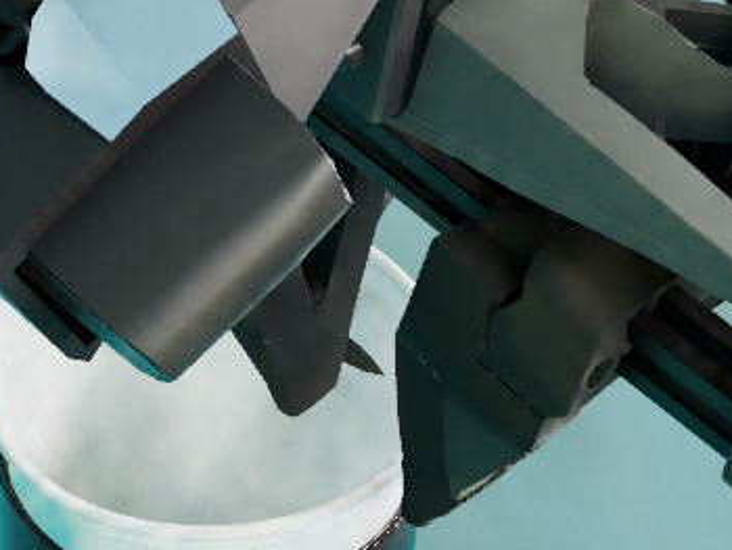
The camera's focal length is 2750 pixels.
- the point at 597,251 vs the point at 687,440, which is further away
- the point at 687,440
- What's the depth to the point at 3,333?
- 46.0 centimeters
- What's the depth of the point at 321,287 in this frame?
- 42.6 centimeters
